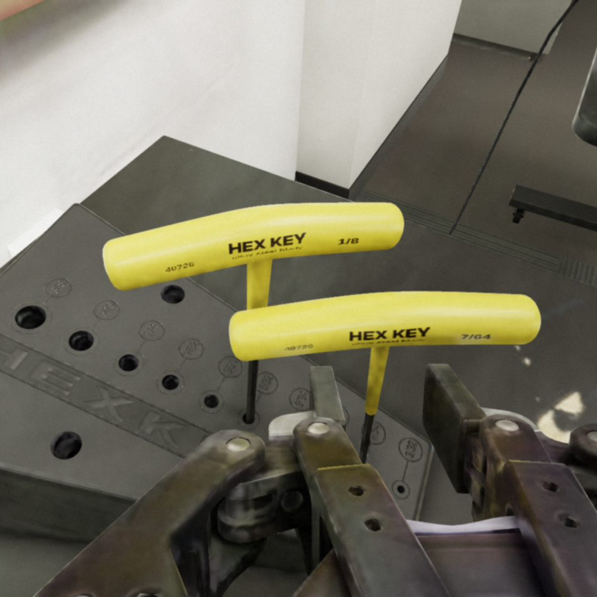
**Question:** Relative to the gripper, is point (139, 455) on the left?
**Answer:** yes

**Question:** Check the distance from my fingertips to point (444, 516).
**Answer:** about 0.078 m

**Question:** left or right for point (114, 193)
**Answer:** left

**Question:** How far is point (139, 455) in front of your fingers, counting only the gripper's forward direction?
**Answer:** about 0.015 m

